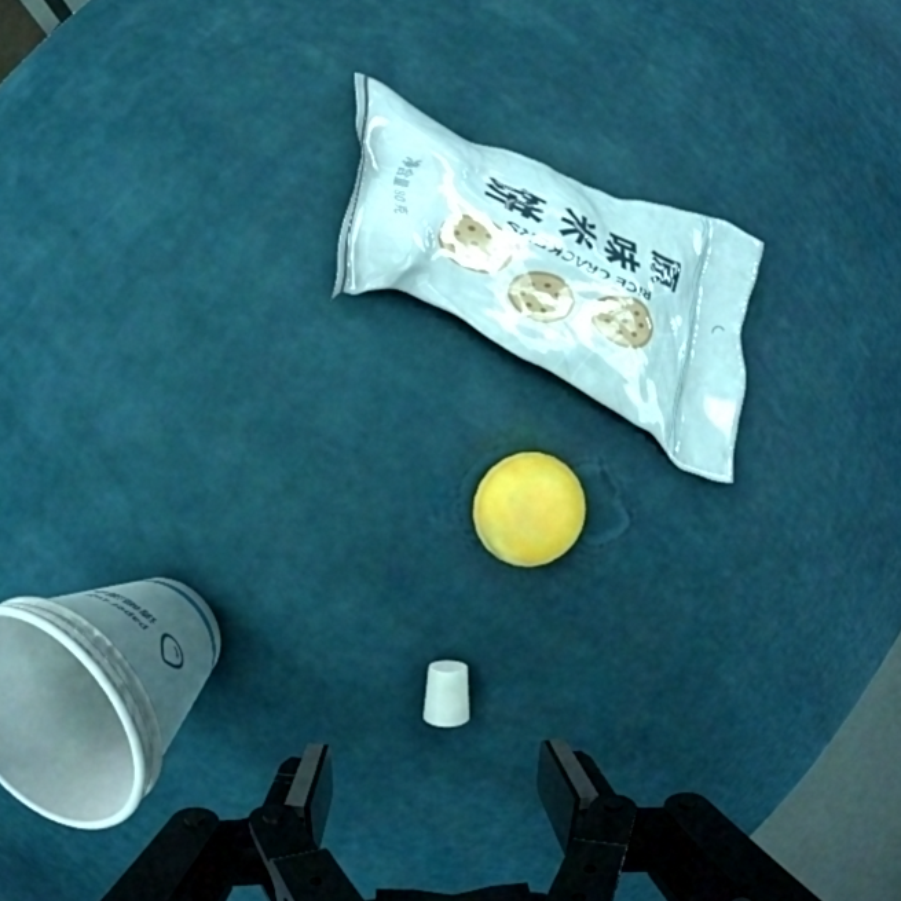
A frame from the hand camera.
Question: Is the tool tip left of the snack bag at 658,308?
Answer: Yes

Question: To center the yellow round toy on the gripper's axis, what sideways and vertical motion is required?
Answer: 3.7 cm right and 8.7 cm up, roughly.

Question: Sideways distance, fingertips to the point at 347,714?
Answer: About 3.5 cm left, I think.

Question: Please report the left/right offset of the point at 249,522 from the gripper.
Answer: Probably 7.6 cm left.

